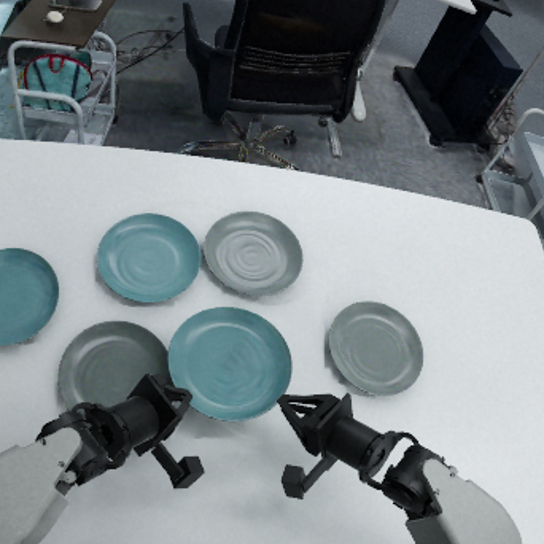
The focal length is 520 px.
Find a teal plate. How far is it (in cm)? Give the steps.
Position in the image: (240, 384)
Edge pixels: (168, 364), (292, 364)
Size in pixels = 292 - 168 = 124 px
Actual size ≈ 18.4 cm
Distance = focal length × actual size / size in pixels = 520 × 18.4 / 124 = 77.2 cm
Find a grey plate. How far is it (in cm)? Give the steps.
Position in the image: (274, 250)
Edge pixels: (203, 253), (301, 253)
Size in pixels = 301 - 203 = 98 px
Actual size ≈ 18.3 cm
Distance = focal length × actual size / size in pixels = 520 × 18.3 / 98 = 97.1 cm
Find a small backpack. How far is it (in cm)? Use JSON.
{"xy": [56, 78], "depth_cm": 138.0}
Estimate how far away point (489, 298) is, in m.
1.063
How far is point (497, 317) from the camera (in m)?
1.045
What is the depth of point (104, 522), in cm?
68.1
